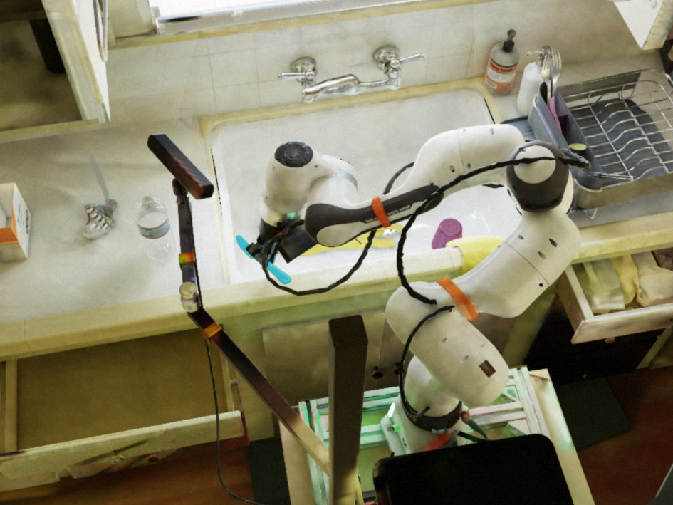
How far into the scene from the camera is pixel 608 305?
6.406 feet

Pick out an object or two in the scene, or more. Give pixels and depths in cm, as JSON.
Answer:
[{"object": "soap bottle", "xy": [501, 84], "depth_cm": 213.8}, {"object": "dish rack", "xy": [628, 191], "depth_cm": 188.0}, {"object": "open drawer", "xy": [633, 319], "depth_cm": 194.4}]

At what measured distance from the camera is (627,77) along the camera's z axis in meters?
2.065

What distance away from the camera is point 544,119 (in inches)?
77.07

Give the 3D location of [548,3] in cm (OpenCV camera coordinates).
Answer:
(51.5, -60.3, 204.0)

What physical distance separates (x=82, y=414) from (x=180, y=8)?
0.924 m

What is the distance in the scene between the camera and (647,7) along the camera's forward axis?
173.6 cm

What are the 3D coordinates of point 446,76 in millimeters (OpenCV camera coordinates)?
(285, -456, 2179)

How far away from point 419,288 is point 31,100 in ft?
2.780

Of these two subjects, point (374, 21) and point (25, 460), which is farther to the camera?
point (374, 21)

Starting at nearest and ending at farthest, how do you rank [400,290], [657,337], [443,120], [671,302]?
[400,290]
[671,302]
[443,120]
[657,337]

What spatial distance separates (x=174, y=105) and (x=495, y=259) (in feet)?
3.273

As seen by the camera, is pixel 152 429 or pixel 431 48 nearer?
pixel 152 429

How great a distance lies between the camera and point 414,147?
7.437 ft

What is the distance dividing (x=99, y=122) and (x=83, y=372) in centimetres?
61.1

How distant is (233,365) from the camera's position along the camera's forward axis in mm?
1410

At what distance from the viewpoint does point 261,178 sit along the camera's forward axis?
222.3 cm

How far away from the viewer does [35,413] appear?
186.1 centimetres
